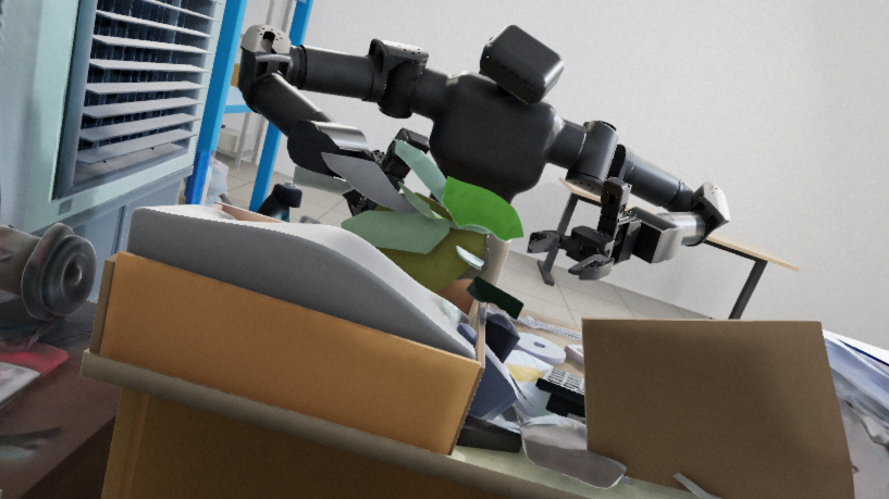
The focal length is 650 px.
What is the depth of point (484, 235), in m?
0.829
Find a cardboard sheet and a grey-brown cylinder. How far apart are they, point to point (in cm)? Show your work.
Cardboard sheet: at (653, 397), depth ~ 62.3 cm
Grey-brown cylinder: at (22, 269), depth ~ 98.7 cm
Offset in the image plane ~ 88.2 cm
Depth offset = 98.7 - 62.3 = 36.4 cm
Total distance = sqrt(offset in the image plane**2 + depth offset**2) = sqrt(88.2**2 + 36.4**2) = 95.4 cm
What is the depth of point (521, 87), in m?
1.263
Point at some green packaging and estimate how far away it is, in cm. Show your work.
Location: (472, 198)
Edge pixels: (441, 199), (522, 225)
Size in the image = sqrt((522 - 441)**2 + (225 - 199)**2) = 85 px
True size ~ 10.0 cm
Distance = focal length * true size / size in the image = 650 * 10.0 / 85 = 76.5 cm
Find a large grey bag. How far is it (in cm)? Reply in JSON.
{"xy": [257, 248], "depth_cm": 57.9}
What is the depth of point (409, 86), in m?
1.354
